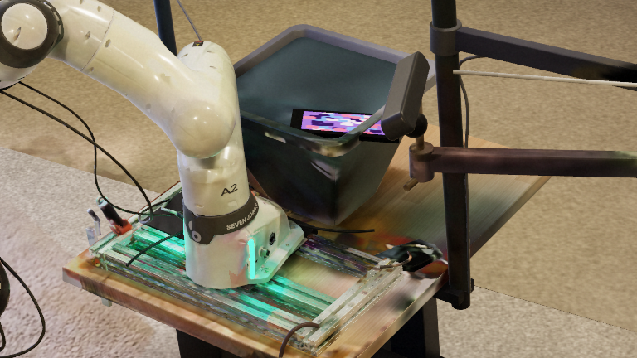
distance from camera to the point at column 151, row 316? Use a full sentence.
The camera depth at the point at column 151, row 316 is 250 cm.
distance from camera to the power cord @ column 290, row 334? Use a full sentence.
The camera depth at the power cord @ column 290, row 334 is 232 cm.
distance from camera to the point at column 303, row 292? Use a full sentence.
The camera depth at the point at column 303, row 292 is 243 cm.
distance from camera to the point at column 198, row 332? Use a full sentence.
The camera depth at the point at column 198, row 332 is 244 cm.
distance from camera to the point at column 469, row 249? Use a full sentence.
The camera depth at the point at column 469, row 249 is 245 cm.
distance from camera to the point at column 206, row 203? Use a full sentence.
The camera depth at the point at column 206, row 203 is 236 cm.
